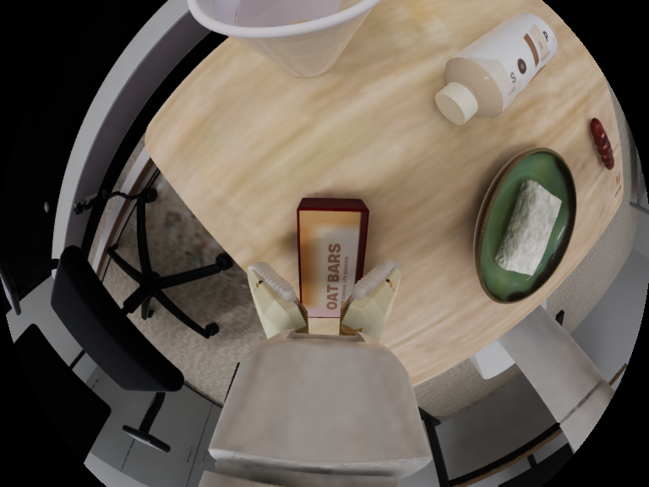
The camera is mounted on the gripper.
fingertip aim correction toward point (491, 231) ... 19.6 cm to the right, 3.7 cm up.
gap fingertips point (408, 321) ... 16.2 cm.
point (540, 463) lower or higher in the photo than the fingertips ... Lower.
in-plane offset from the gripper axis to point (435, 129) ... 11.3 cm to the right, 14.0 cm up.
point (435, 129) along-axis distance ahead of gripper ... 3.5 cm.
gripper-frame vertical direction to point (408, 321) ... Down.
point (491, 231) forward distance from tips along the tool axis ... 1.7 cm.
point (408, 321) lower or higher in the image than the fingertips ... Lower.
